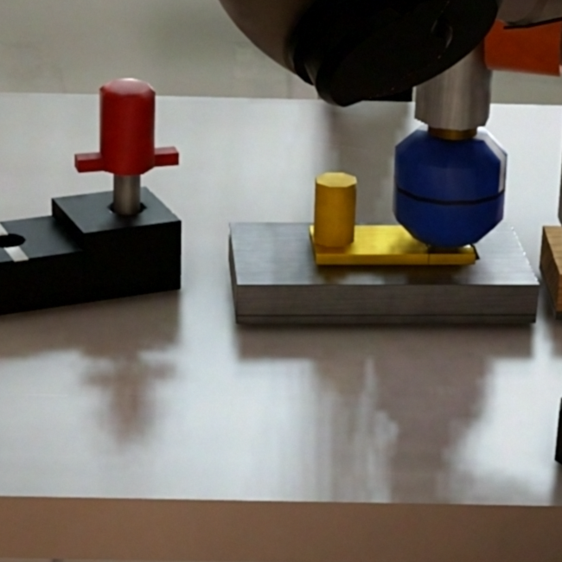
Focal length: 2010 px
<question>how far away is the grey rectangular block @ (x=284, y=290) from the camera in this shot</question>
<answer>About 0.827 metres.</answer>
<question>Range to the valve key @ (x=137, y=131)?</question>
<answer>The valve key @ (x=137, y=131) sits about 0.838 metres away.</answer>
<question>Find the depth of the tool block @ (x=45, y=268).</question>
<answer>Somewhere near 0.835 metres.</answer>
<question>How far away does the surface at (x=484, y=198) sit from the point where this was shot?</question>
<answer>It's roughly 0.834 metres from the lens.</answer>
